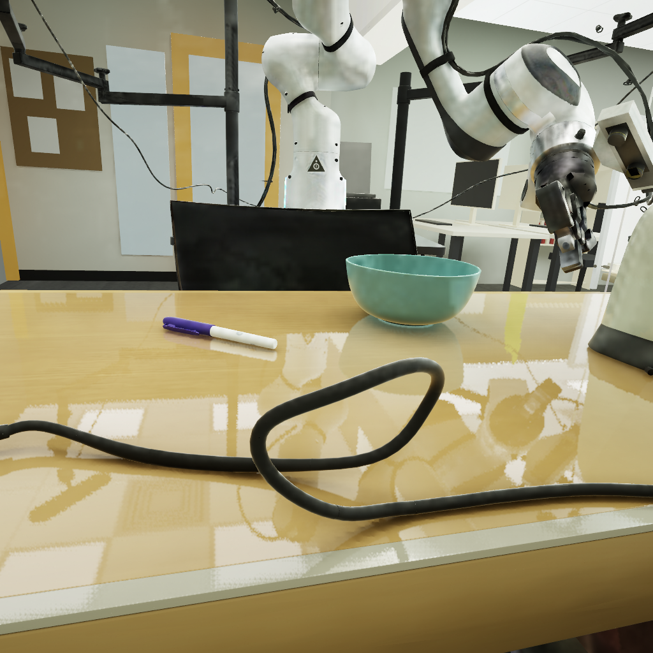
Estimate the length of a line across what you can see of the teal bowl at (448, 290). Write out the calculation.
Physical size ≈ 14.8 cm
Edge pixels: (349, 286), (472, 294)
Size in the image = sqrt((472 - 349)^2 + (294 - 286)^2) = 123 px
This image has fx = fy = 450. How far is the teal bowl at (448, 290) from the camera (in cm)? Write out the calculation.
Distance = focal length * physical size / size in the image = 450 * 14.8 / 123 = 54.1 cm
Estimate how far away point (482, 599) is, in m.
0.222
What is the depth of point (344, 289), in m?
0.854
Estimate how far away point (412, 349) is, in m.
0.480
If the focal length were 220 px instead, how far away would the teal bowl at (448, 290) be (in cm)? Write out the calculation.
Distance = focal length * physical size / size in the image = 220 * 14.8 / 123 = 26.5 cm
